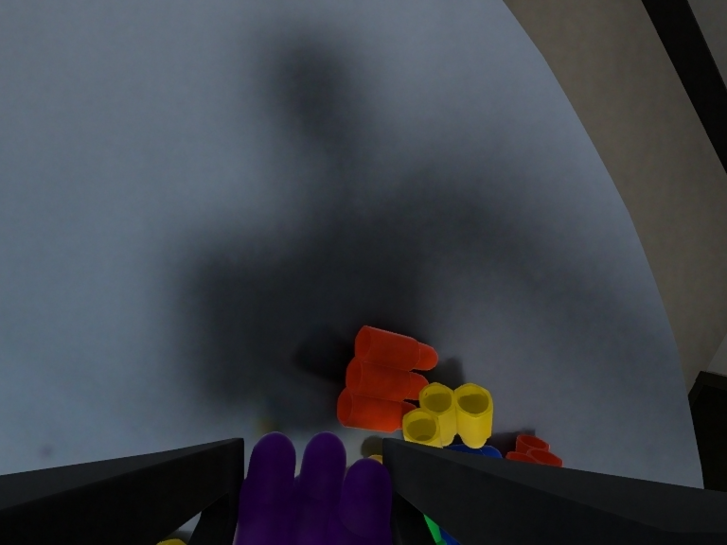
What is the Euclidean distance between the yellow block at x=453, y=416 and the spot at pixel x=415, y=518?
7.8cm
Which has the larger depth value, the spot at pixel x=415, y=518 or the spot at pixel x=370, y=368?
the spot at pixel x=370, y=368
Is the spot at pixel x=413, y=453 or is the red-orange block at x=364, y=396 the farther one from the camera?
the red-orange block at x=364, y=396
